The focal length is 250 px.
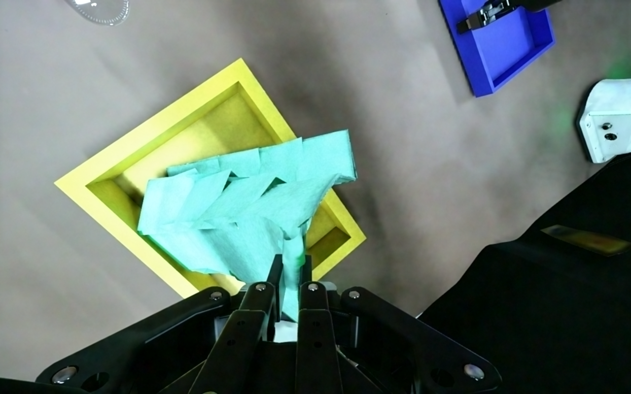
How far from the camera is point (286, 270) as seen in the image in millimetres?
141

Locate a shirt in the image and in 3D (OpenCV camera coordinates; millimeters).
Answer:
(280, 213), at (-27, 13, 193)

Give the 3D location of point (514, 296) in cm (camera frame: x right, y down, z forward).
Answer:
(43.7, 22.0, 55.3)

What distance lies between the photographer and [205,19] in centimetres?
39.9

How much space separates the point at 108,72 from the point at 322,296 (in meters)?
0.469

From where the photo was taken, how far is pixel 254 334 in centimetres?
7.9

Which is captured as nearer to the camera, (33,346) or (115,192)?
(115,192)

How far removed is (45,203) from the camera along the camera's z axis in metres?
0.377

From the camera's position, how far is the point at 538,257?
59.6 cm

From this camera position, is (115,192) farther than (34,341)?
No

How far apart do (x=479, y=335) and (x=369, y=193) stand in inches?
14.82

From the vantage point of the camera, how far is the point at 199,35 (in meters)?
0.400

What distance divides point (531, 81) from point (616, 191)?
38.1 centimetres

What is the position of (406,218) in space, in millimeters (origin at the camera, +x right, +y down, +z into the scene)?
(211, 51, 580)

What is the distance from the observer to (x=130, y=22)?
0.372 metres

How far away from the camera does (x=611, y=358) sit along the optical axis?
40.7 centimetres

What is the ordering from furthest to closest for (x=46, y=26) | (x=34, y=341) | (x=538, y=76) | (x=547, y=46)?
(x=538, y=76) > (x=547, y=46) > (x=34, y=341) > (x=46, y=26)

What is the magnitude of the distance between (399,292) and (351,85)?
0.484 meters
